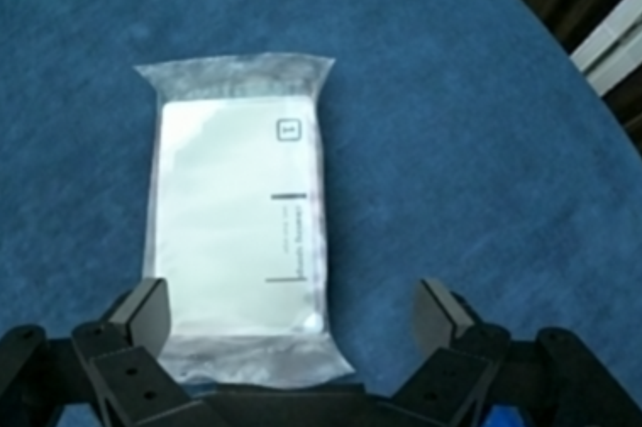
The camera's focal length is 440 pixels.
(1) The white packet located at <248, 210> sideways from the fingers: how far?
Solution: From here, 1.7 cm left.
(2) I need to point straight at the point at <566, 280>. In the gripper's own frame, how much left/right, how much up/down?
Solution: The alignment correction needed for the point at <566, 280> in gripper coordinates is 14.5 cm right and 1.8 cm down.
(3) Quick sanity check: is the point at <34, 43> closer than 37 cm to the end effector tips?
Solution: yes
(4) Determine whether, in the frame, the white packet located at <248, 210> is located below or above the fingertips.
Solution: The white packet located at <248, 210> appears above the fingertips in the frame.
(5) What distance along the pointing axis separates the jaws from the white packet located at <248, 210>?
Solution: Roughly 2.9 cm.
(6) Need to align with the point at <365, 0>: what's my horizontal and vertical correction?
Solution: Move 4.3 cm right and 13.2 cm up to align with the point at <365, 0>.
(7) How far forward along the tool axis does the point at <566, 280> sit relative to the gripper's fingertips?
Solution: I'd say 4.3 cm.
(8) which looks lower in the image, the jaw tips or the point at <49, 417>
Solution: The point at <49, 417> is lower in the image.
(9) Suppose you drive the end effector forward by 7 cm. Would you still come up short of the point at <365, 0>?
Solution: yes
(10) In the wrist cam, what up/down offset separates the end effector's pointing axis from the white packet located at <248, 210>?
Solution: 2.5 cm up in the wrist view.
